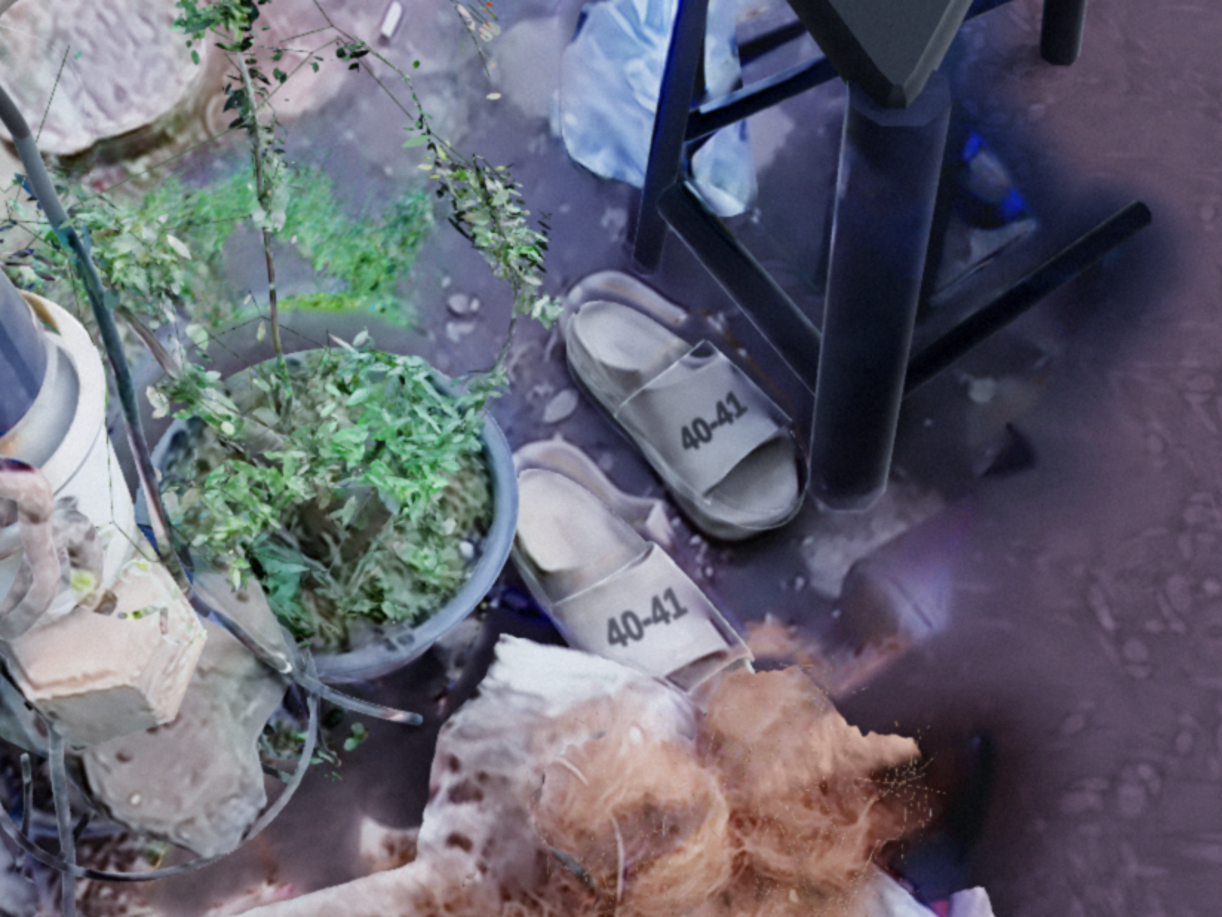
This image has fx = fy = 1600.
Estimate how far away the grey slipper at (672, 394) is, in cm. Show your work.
Physical span ~ 28.1 cm
Edge pixels: (582, 304), (794, 516)
Span in the image = sqrt((794 - 582)**2 + (516 - 304)**2) = 300 px
Depth = focal length * physical span / span in the image = 1600 * 28.1 / 300 = 149.9 cm
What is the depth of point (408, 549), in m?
1.232
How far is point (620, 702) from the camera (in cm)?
121.4
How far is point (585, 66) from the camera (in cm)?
155.7
